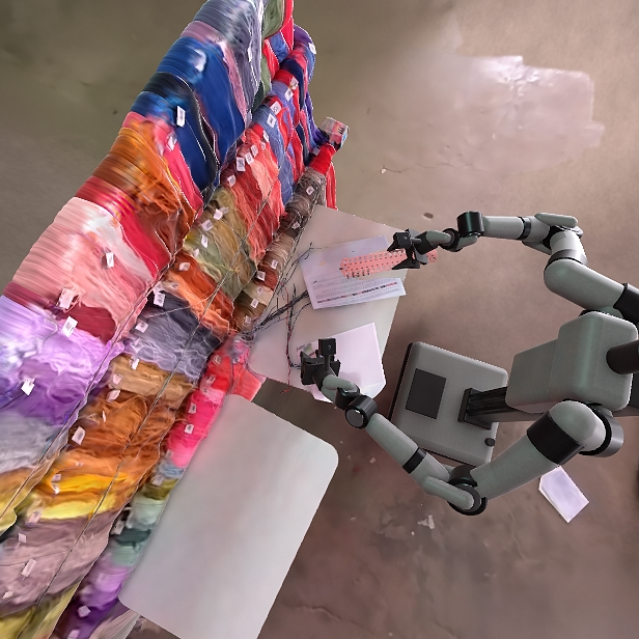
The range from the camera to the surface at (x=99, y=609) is 1035 millimeters.
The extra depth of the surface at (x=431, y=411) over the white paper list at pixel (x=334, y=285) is 624 millimeters.
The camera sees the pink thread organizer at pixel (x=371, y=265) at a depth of 1282 millimeters.
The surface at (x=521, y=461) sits 840 millimeters from the camera.
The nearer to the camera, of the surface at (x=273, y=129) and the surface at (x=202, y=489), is the surface at (x=273, y=129).
